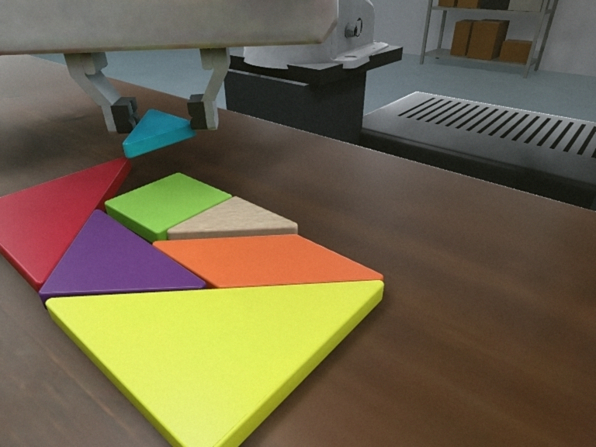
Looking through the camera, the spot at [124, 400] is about 12.8 centimeters away.
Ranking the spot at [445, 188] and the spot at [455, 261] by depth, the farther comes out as the spot at [445, 188].
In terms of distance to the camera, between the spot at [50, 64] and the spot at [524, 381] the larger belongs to the spot at [50, 64].
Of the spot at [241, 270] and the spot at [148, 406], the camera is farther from the spot at [241, 270].
